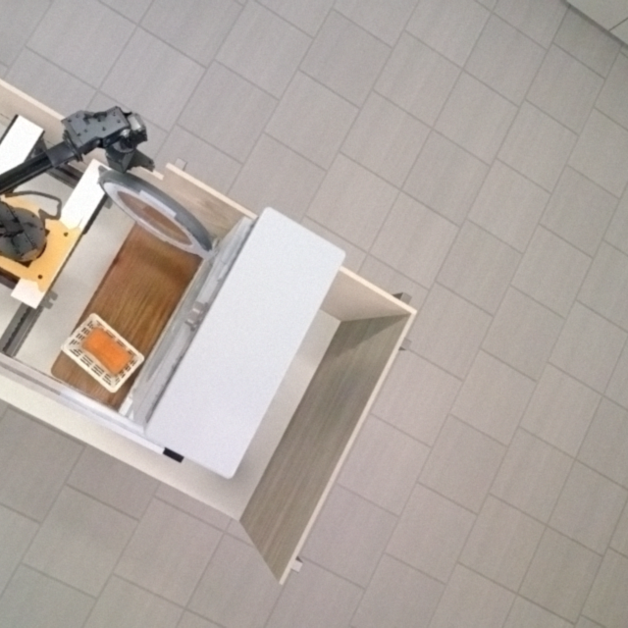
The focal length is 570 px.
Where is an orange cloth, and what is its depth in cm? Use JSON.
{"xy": [103, 343], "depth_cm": 121.7}
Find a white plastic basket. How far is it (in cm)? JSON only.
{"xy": [94, 323], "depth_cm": 122.9}
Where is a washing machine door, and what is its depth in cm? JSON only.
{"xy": [172, 219], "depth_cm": 98.5}
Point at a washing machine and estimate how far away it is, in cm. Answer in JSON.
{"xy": [292, 274], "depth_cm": 84.3}
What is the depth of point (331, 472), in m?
1.048
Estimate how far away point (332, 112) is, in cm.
231.4
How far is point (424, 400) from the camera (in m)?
2.317
